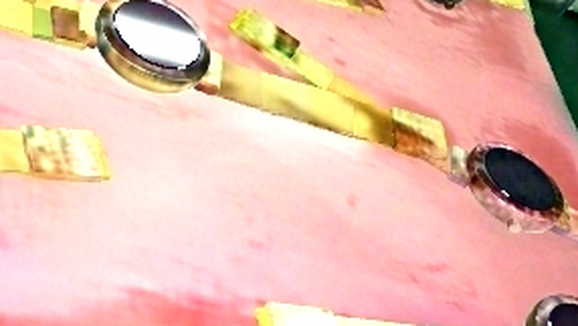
> the round watch at 152,27 vs the point at 378,3, which is further away
The point at 378,3 is farther.
> i need the depth for the point at 530,213
In centimetres, please.
It's 36.4 cm away.
> Report the depth value at the point at 479,146. In centimetres, please.
Depth: 37.9 cm.
